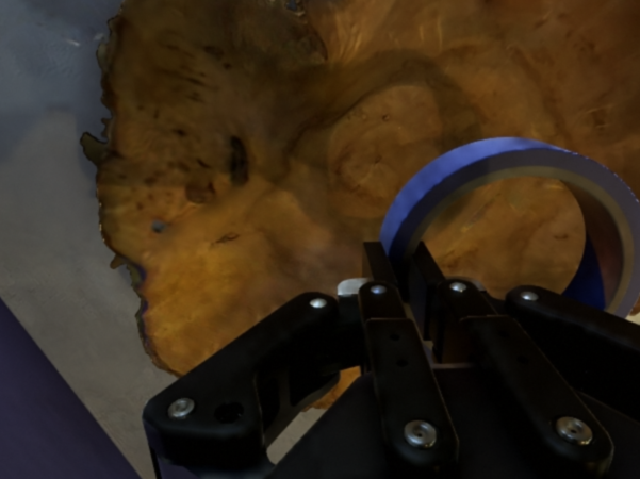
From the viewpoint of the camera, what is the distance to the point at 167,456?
8.2 cm

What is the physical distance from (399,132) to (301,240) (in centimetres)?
7.6

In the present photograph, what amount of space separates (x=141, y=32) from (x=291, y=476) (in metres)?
0.166

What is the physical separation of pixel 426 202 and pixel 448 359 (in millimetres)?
54

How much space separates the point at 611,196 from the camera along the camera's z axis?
0.478 feet

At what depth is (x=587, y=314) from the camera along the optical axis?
0.111 metres

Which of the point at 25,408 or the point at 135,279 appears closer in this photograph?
the point at 135,279

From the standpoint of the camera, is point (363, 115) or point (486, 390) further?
point (363, 115)

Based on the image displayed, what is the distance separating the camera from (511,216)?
0.239 metres

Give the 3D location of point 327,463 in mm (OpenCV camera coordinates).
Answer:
(1, 39, 75)

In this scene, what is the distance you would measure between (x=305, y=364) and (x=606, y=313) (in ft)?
0.263

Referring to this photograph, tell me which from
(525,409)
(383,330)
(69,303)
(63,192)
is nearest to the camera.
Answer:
(525,409)

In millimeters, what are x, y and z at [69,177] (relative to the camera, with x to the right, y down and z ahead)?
(-138, -34, 236)

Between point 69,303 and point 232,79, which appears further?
point 69,303

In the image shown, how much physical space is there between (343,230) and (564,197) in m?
0.121

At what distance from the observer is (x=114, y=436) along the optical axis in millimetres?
303

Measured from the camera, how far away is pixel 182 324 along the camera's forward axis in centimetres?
22.3

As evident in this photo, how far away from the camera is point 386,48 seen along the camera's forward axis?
0.643 feet

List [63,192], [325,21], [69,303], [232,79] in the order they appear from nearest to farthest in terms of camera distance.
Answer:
[325,21]
[232,79]
[63,192]
[69,303]

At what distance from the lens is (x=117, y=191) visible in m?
0.186

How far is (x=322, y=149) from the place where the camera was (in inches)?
8.82

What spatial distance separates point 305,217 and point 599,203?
0.431 feet

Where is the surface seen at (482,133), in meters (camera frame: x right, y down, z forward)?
(0.084, -0.055, 0.224)
